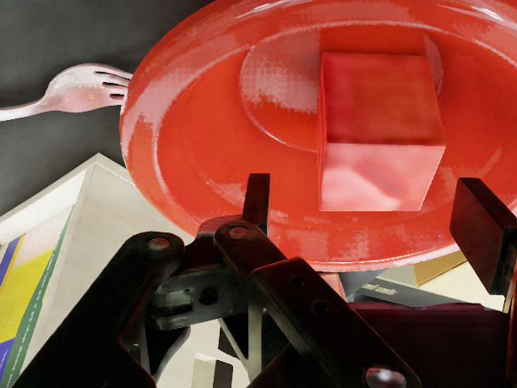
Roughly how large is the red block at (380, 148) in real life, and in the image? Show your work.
Physical size ≈ 6.8 cm
Endpoints: (380, 54), (380, 210)
Size in pixels = 210 - 54 = 156 px
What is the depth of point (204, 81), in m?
0.185
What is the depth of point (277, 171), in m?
0.255
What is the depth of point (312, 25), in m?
0.137
